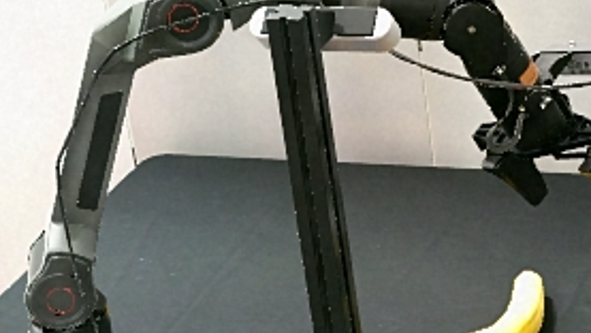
> Tell me the distance from the viewpoint to the point at [353, 191]. I need it in metres.
2.40 metres
> Report the depth value at the point at [161, 107]. I need it in metres.
2.56 metres
> Tell me the distance from the viewpoint to the point at [461, 184]. I need it in metres.
2.38 metres
> Tell me how far it is between the point at [461, 184] and the point at [391, 223]. I need it in metres.
0.12 metres
> For this image, is the point at [391, 223] less than 5 metres away from the camera? Return a boolean.
True
